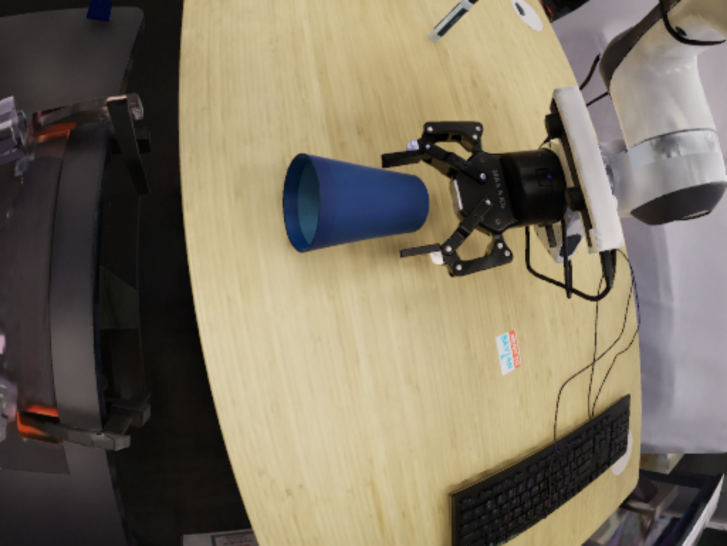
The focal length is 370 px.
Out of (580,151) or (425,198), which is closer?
(580,151)

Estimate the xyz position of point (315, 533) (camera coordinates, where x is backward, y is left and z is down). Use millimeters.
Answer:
(-316, 49, 268)

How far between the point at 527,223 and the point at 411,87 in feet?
0.792

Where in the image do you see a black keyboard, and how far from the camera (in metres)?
[554, 467], 0.434 metres

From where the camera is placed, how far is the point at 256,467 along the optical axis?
12.01 inches

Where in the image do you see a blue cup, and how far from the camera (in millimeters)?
[385,204], 316 millimeters

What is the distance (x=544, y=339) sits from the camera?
48.0 centimetres

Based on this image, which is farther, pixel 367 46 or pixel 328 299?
pixel 367 46

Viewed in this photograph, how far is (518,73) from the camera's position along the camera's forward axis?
0.550m

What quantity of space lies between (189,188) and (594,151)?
347mm

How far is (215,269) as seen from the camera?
0.316m

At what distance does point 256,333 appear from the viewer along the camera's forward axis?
32.4 cm

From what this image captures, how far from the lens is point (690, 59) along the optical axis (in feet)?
0.618

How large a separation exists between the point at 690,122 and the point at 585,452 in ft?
1.625

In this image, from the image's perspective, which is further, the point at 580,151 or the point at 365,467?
the point at 365,467

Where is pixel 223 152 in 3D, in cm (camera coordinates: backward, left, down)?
(-33.0, 13.5, -11.6)

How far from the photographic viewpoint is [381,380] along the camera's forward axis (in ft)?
1.211

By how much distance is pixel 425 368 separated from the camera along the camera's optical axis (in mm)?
392

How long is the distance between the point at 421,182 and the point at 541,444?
409mm
